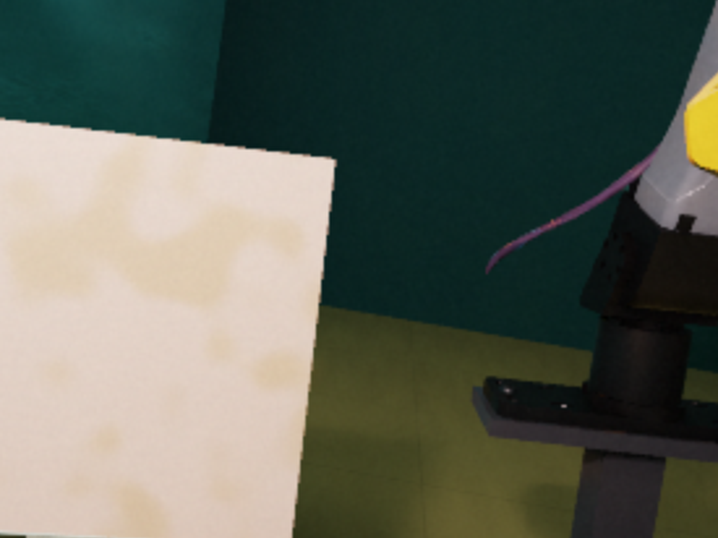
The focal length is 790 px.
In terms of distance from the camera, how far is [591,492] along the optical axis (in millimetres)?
562

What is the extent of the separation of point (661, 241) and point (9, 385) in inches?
16.40

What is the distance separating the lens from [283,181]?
0.159m

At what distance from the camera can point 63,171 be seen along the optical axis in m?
0.152

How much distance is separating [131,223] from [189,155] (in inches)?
0.70

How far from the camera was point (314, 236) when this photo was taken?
161 millimetres

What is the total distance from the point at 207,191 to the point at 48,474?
0.067 m

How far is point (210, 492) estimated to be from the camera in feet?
0.543

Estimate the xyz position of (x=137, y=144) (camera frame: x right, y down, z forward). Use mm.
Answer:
(-44, -24, 153)

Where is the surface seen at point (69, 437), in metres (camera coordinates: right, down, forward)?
(-0.059, 0.034, 0.160)

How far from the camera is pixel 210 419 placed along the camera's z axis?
163 millimetres

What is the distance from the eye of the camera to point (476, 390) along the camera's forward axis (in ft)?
1.929

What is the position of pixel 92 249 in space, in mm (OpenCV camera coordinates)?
(-53, -4, 155)

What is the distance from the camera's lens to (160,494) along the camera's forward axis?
0.538 feet

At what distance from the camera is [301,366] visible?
164 mm
